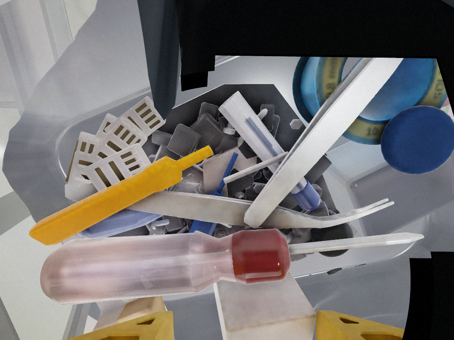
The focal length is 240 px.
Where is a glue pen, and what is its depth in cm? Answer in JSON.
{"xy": [262, 146], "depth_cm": 8.1}
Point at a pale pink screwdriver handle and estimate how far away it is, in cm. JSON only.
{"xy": [156, 261], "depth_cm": 7.5}
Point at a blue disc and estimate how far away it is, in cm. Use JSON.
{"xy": [413, 134], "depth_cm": 6.9}
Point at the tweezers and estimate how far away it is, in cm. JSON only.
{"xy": [362, 82], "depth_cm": 6.2}
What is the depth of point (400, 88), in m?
0.081
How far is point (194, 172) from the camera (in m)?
0.092
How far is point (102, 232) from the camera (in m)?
0.091
